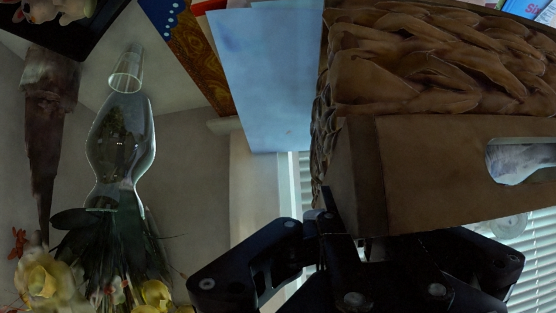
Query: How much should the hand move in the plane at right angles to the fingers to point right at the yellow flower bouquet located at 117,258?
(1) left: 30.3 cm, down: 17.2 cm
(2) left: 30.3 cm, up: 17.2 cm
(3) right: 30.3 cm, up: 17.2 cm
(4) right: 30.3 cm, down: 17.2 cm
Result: 1
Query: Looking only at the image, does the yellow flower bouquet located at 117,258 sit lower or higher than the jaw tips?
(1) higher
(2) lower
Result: 2
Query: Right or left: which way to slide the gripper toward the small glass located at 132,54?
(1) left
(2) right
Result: 1
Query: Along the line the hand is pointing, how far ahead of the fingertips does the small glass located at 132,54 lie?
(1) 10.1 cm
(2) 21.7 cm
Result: 2
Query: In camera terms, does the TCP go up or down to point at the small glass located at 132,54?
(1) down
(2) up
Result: 2
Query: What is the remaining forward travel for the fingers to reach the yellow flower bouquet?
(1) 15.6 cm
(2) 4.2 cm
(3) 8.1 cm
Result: 1
